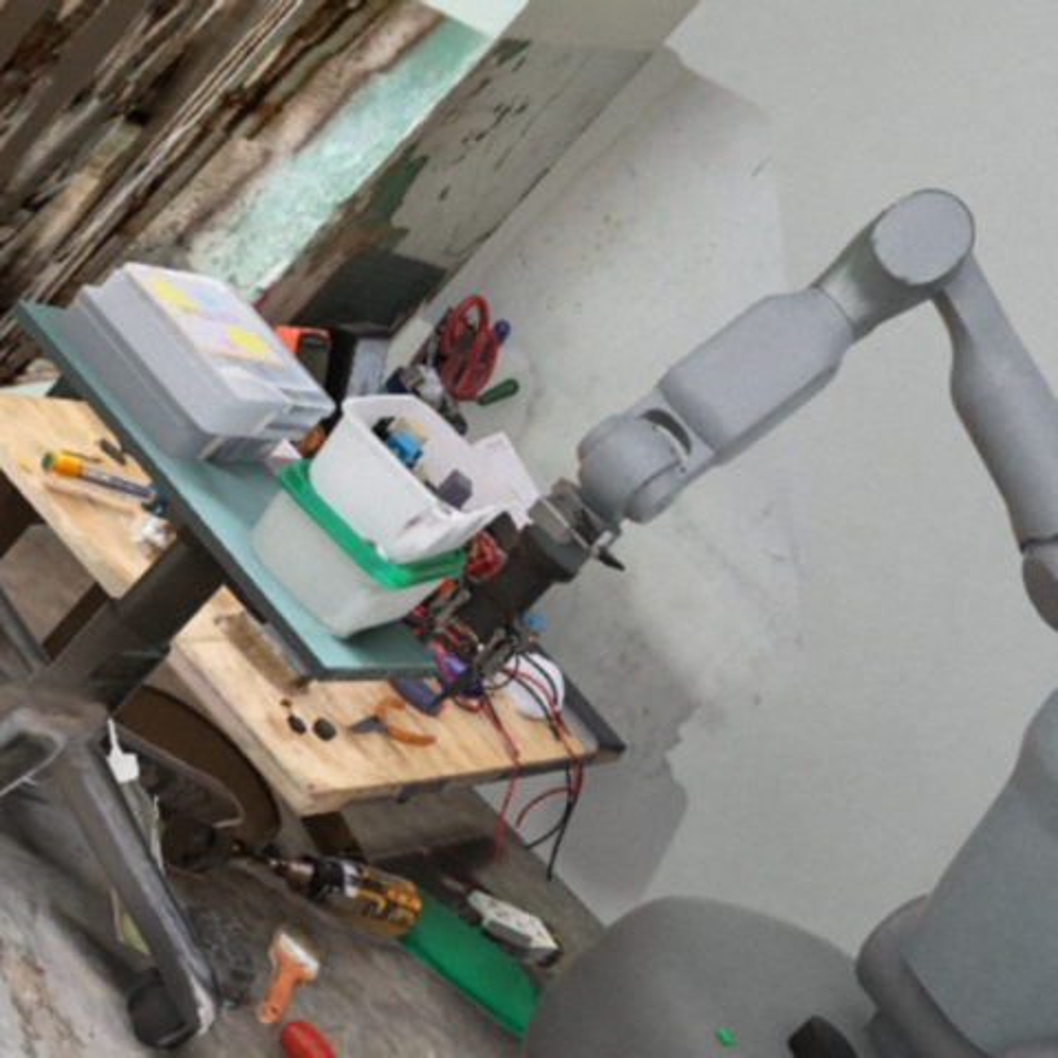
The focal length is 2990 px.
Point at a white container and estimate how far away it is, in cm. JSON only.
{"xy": [344, 598], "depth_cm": 234.0}
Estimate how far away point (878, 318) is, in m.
2.824
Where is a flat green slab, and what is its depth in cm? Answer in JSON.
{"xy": [505, 986], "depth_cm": 309.3}
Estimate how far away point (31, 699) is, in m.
2.512
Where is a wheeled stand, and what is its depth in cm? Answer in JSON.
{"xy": [31, 691], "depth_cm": 251.6}
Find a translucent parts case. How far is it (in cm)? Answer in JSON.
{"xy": [225, 353], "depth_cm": 242.8}
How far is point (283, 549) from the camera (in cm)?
234.9
